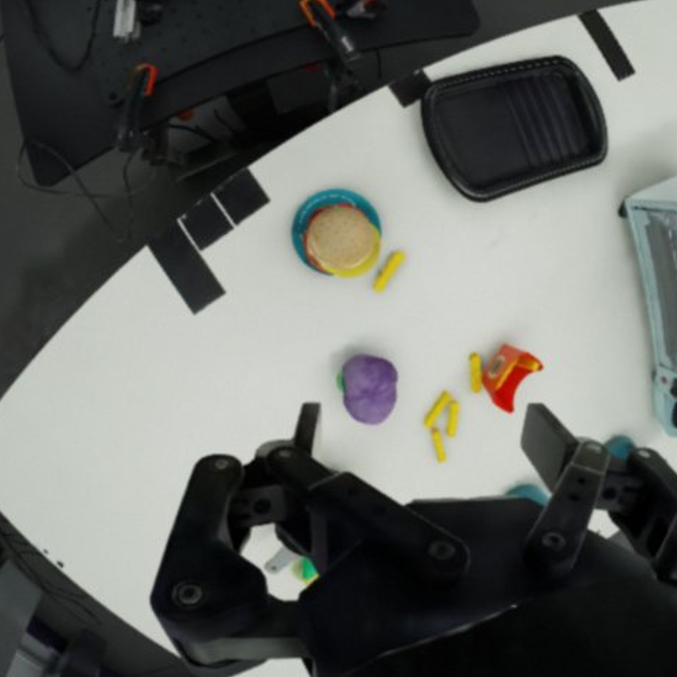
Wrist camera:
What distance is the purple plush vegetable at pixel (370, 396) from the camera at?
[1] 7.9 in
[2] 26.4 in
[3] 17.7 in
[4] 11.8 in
[3] 17.7 in
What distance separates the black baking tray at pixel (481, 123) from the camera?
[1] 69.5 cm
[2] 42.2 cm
[2] 42.2 cm
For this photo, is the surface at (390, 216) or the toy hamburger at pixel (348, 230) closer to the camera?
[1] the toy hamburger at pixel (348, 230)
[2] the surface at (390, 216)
[1] the toy hamburger at pixel (348, 230)
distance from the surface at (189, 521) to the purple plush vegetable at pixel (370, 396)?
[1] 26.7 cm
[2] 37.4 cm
[2] 37.4 cm
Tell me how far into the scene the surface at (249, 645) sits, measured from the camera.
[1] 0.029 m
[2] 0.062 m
[2] 0.062 m
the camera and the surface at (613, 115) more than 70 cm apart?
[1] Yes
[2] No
[2] No
